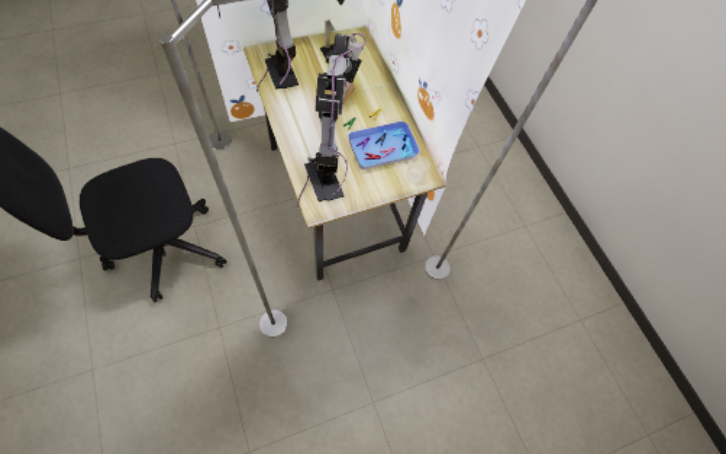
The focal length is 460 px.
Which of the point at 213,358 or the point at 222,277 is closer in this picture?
the point at 213,358

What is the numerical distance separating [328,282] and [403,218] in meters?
0.586

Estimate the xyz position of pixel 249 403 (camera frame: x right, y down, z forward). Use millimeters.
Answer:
(-531, 830, 2145)

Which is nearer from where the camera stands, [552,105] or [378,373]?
[378,373]

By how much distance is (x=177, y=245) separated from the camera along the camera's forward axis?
2.336 meters

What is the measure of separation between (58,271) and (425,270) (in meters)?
1.928

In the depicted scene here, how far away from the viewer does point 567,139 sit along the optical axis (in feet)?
8.477

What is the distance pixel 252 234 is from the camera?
2543 mm

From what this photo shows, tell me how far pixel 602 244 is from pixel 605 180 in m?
0.382

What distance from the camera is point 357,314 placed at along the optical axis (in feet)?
7.805

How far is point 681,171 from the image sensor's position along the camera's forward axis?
1.975 metres

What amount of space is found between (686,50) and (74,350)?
117.63 inches

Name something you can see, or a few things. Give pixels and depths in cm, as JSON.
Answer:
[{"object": "chair", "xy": [138, 189], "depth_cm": 206.9}, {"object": "blue tray", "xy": [371, 144], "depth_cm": 196.2}]

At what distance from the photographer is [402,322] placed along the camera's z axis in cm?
237.6

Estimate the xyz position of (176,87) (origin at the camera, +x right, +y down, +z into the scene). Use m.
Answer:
(-1.221, -0.909, 2.979)

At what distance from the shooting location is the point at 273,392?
2175 mm

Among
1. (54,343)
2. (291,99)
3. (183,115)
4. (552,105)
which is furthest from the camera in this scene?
(183,115)

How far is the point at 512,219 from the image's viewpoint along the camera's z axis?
106.64 inches
